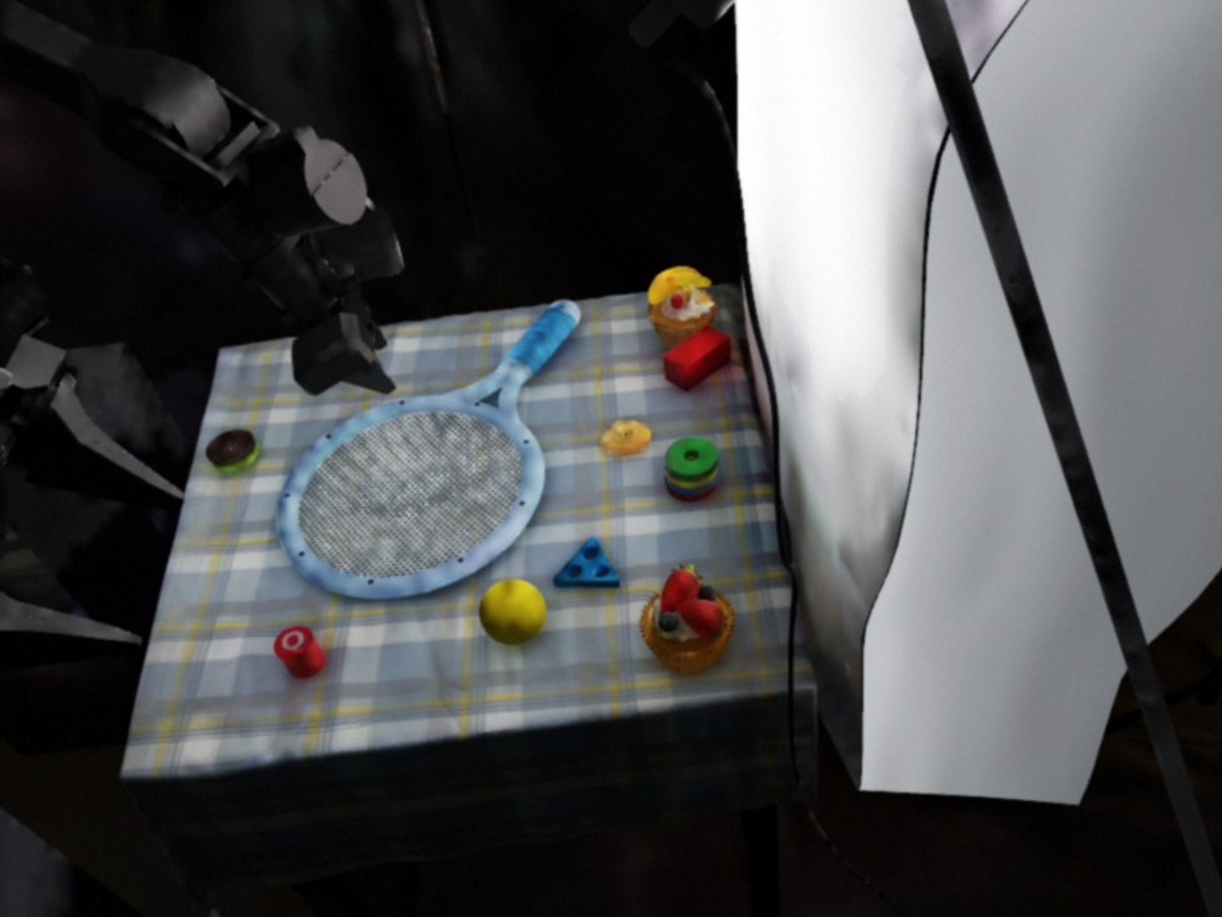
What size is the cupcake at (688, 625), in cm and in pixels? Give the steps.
True span: about 6.9 cm
Edge pixels: (653, 593), (722, 656)
Span in pixels = sqrt((722 - 653)^2 + (656 - 593)^2) = 93 px
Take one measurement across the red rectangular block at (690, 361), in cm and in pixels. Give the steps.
True span: about 7.0 cm
Edge pixels: (666, 379), (727, 336)
Span in pixels = sqrt((727 - 666)^2 + (379 - 336)^2) = 75 px
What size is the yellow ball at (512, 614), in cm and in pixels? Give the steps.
True span: about 4.9 cm
Edge pixels: (512, 579), (512, 645)
Span in pixels = 645 - 579 = 66 px
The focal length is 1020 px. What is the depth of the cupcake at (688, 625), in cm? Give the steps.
Distance from the camera = focal length * true span / span in pixels = 1020 * 6.9 / 93 = 75.7 cm
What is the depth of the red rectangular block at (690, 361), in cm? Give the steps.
Distance from the camera = focal length * true span / span in pixels = 1020 * 7.0 / 75 = 95.2 cm
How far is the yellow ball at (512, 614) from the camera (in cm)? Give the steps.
Distance from the camera = focal length * true span / span in pixels = 1020 * 4.9 / 66 = 75.7 cm
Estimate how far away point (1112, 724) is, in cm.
138.5
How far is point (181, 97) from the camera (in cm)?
69.1
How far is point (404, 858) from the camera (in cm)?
85.6
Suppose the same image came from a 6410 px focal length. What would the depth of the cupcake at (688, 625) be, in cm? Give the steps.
Distance from the camera = focal length * true span / span in pixels = 6410 * 6.9 / 93 = 475.6 cm
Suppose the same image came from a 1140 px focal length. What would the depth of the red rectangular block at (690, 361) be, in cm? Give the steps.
Distance from the camera = focal length * true span / span in pixels = 1140 * 7.0 / 75 = 106.4 cm
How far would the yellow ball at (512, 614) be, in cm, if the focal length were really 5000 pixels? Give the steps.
Distance from the camera = focal length * true span / span in pixels = 5000 * 4.9 / 66 = 371.2 cm
